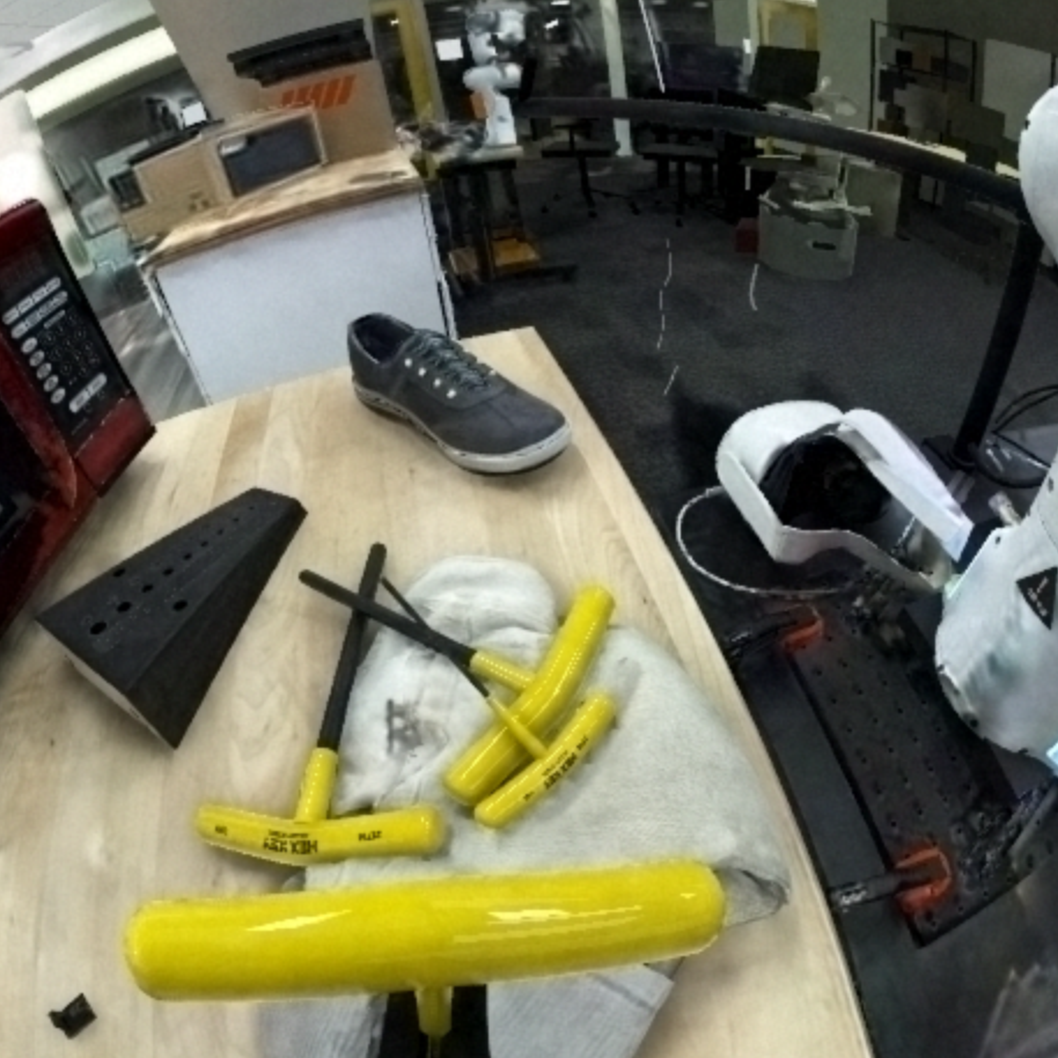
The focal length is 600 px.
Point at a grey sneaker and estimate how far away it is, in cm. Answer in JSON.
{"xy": [468, 429], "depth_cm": 41.6}
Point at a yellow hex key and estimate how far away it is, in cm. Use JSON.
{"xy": [283, 952], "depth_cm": 5.8}
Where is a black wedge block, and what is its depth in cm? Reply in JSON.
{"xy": [167, 600], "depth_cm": 34.9}
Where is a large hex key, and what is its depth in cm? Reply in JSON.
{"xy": [556, 693], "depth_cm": 26.8}
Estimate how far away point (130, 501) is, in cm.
50.4
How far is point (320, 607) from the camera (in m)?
0.38
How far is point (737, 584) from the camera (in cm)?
47.1
